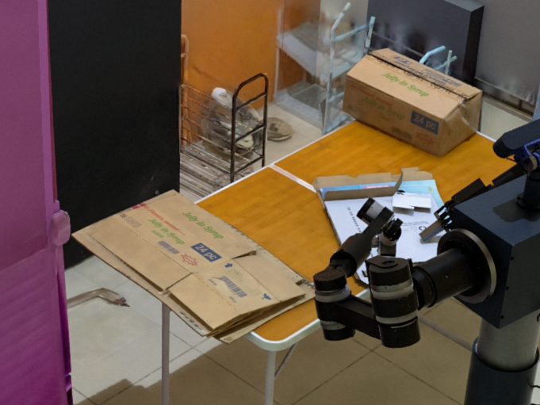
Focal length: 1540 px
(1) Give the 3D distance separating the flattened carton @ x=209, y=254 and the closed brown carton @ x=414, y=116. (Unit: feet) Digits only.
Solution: 3
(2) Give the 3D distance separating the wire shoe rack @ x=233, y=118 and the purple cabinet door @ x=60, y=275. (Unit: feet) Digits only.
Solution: 6
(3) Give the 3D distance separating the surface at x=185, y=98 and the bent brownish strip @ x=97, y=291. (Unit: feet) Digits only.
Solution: 3
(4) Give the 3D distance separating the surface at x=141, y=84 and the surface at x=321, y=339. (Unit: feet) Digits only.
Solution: 3
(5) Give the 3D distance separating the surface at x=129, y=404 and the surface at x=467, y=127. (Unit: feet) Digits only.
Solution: 4
